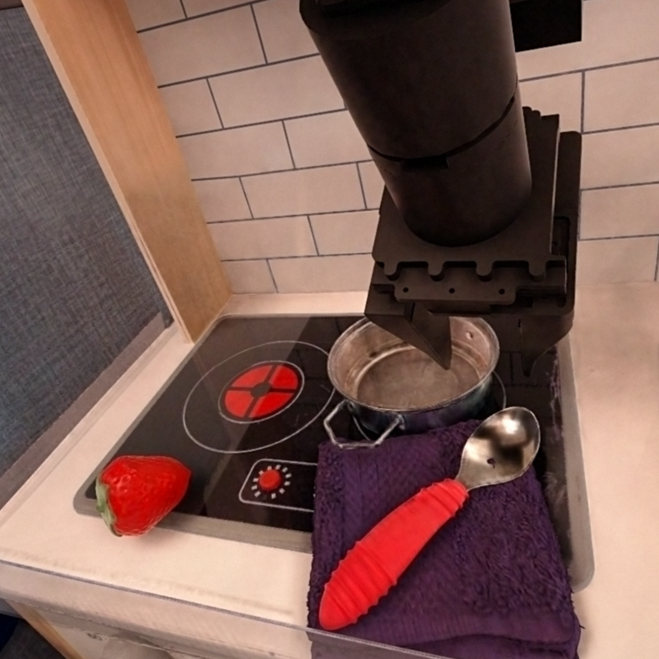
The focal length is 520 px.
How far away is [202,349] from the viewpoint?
1.358 feet

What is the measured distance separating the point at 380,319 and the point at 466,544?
10.5cm

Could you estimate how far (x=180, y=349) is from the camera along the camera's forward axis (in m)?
0.43

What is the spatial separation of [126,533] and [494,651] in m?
0.18

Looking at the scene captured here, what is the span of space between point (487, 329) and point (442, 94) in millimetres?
183

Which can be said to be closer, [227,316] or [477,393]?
[477,393]

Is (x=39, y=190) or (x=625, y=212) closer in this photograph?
(x=625, y=212)

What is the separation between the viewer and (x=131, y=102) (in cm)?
35.8

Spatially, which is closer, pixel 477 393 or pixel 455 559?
pixel 455 559

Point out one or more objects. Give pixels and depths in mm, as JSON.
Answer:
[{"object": "red strawberry", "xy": [143, 491], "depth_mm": 260}]

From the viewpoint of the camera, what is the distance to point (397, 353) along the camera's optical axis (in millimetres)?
350

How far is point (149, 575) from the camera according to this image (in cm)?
26.4

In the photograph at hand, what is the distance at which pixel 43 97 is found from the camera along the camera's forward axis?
43.7 centimetres

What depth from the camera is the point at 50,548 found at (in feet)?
0.96

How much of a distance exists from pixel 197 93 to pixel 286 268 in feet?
0.50

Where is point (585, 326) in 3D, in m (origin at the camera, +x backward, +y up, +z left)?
(-0.336, 0.002, -0.169)

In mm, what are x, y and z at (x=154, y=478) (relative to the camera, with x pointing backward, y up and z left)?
(-268, -75, 88)

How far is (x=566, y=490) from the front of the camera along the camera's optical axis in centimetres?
24.1
